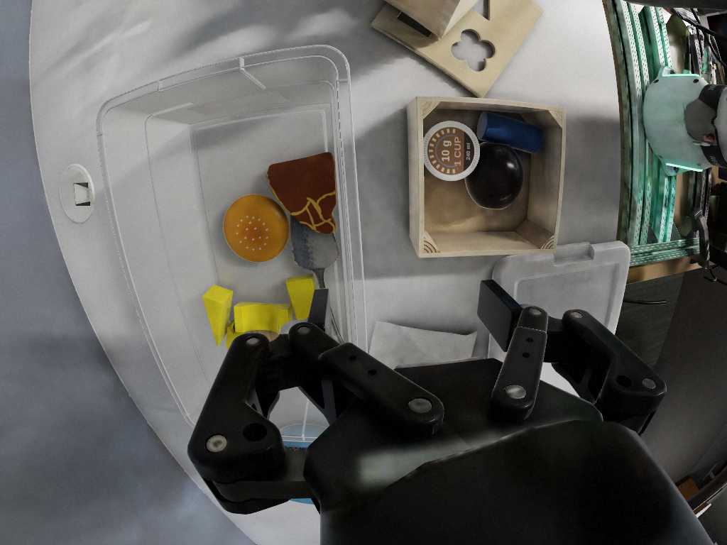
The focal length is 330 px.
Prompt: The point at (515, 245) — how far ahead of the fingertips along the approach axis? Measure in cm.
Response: 10.2 centimetres or so.

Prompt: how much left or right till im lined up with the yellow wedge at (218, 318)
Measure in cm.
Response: My estimate is 17.3 centimetres left.

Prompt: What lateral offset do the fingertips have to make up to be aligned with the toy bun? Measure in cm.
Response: Close to 11.1 centimetres left.

